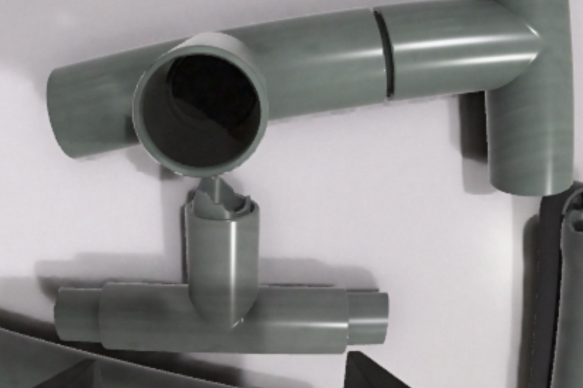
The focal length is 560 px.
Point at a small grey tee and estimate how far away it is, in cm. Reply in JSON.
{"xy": [152, 316], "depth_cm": 19.9}
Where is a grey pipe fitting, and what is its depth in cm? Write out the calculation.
Location: (225, 95)
Opposite edges: (55, 137), (385, 66)
Size in the image = sqrt((385 - 55)^2 + (137 - 66)^2) = 338 px
Actual size: about 10.1 cm
Depth = focal length * actual size / size in the image = 560 * 10.1 / 338 = 16.7 cm
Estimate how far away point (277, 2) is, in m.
0.177
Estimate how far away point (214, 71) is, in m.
0.182
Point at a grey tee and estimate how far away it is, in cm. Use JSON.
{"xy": [525, 19], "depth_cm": 14.9}
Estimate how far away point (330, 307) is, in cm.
20.1
